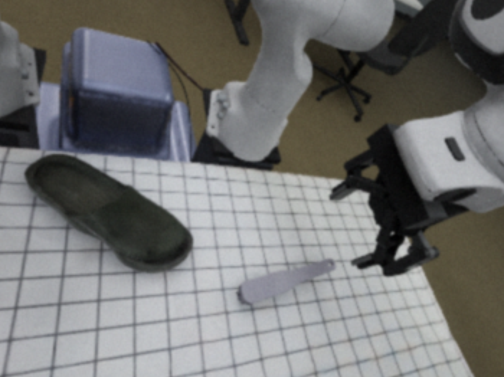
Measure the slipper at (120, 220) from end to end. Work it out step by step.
Actual size: about 27.8 cm
Opposite edges: (35, 161), (182, 263)
Size in the image = sqrt((182 - 35)^2 + (263 - 161)^2) = 179 px
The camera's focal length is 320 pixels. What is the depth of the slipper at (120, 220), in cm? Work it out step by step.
Distance = focal length * actual size / size in the image = 320 * 27.8 / 179 = 49.7 cm
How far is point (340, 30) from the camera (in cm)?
50.1
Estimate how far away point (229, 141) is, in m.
0.695
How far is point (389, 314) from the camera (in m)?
0.665
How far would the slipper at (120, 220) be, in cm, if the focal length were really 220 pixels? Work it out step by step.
Distance = focal length * actual size / size in the image = 220 * 27.8 / 179 = 34.2 cm
